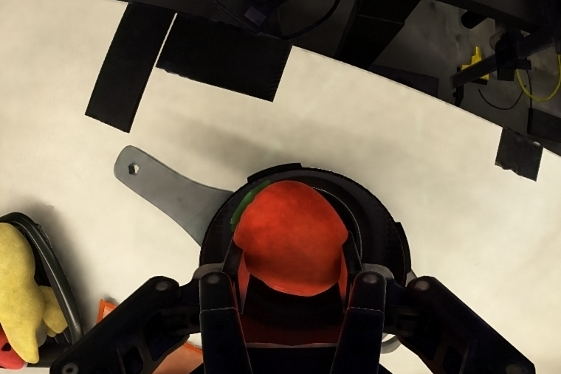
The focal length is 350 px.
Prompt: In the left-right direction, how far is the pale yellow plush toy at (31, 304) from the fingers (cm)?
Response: left 22.1 cm

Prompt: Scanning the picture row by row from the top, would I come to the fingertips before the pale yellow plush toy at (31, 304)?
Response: yes

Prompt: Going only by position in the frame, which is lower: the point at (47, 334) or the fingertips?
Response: the point at (47, 334)

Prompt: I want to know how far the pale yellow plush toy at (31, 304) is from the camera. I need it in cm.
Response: 21.6 cm

